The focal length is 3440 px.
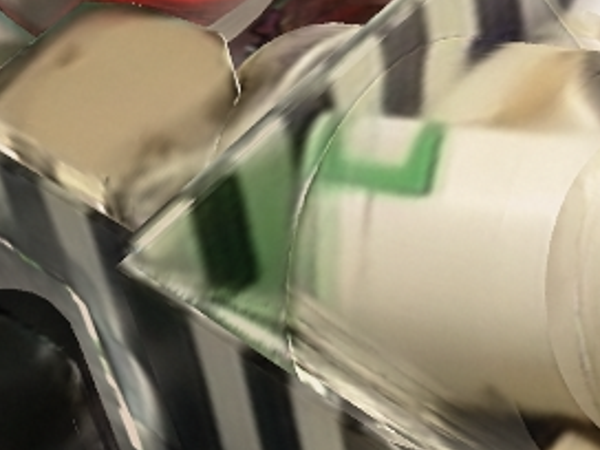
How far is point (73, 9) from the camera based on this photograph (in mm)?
460

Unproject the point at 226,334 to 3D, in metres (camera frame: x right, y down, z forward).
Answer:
(-0.009, 0.013, 0.407)

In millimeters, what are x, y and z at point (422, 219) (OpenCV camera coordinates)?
(15, -1, 419)

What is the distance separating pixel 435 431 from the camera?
433 mm

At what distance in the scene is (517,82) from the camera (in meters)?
0.421

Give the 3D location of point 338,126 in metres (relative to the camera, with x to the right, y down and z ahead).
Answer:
(0.005, -0.012, 0.438)

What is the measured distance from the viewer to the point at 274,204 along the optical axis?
43.4 centimetres

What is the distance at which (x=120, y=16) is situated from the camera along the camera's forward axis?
1.499 feet

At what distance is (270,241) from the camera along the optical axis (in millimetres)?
436

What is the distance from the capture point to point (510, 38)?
1.505 feet

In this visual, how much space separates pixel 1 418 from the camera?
431 millimetres

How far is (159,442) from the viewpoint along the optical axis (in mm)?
456

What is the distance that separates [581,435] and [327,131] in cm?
5.2
